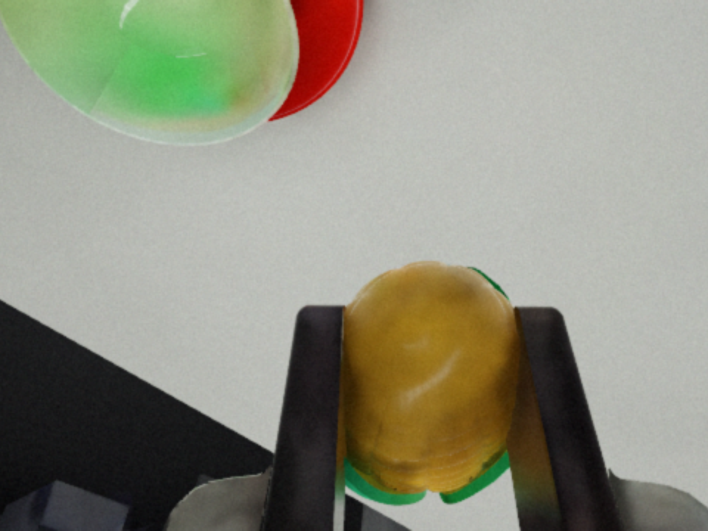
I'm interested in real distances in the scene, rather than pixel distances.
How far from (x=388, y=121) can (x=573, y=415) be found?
18.3cm

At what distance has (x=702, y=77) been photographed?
0.21 meters

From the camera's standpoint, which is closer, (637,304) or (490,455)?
(490,455)

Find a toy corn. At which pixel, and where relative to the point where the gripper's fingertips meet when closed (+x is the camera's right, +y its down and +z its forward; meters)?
[434,335], offset (-0.001, -0.003, -0.022)

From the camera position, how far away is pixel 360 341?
85 mm

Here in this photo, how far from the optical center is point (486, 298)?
0.09 meters

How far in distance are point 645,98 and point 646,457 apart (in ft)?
0.98

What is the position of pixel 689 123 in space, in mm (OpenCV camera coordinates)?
(120, -51, 229)

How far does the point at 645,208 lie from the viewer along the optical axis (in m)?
0.26

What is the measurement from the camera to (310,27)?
21.3 cm

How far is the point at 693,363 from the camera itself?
0.34m

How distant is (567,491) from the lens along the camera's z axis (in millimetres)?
71

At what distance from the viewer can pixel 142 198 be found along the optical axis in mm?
296

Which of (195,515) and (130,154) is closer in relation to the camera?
(195,515)

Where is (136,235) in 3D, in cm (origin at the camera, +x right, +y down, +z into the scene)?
(-10.4, -1.4, 31.7)

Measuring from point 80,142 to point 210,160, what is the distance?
0.05 m

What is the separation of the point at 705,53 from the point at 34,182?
272 mm
